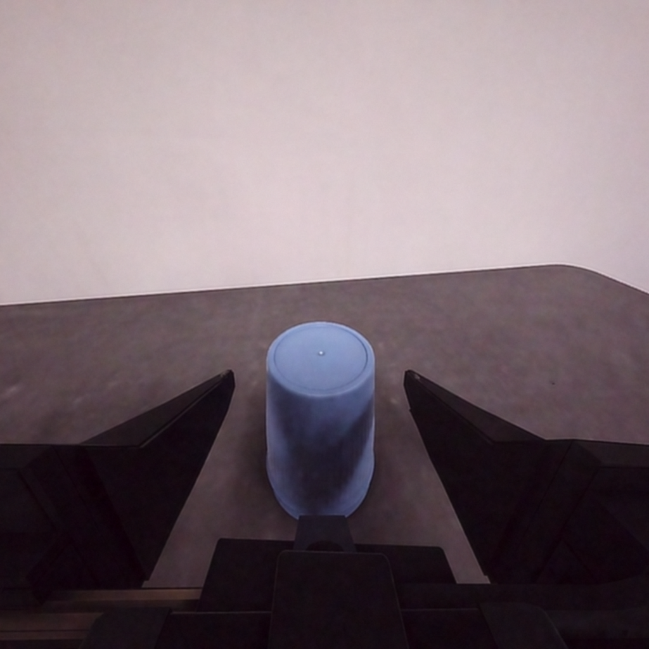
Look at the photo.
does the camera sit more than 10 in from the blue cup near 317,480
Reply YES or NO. NO.
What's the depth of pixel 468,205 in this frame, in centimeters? 44.5
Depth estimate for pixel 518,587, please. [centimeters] 4.1
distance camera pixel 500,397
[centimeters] 26.0
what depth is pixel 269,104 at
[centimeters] 31.5
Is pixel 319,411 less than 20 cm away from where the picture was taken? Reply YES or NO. YES.
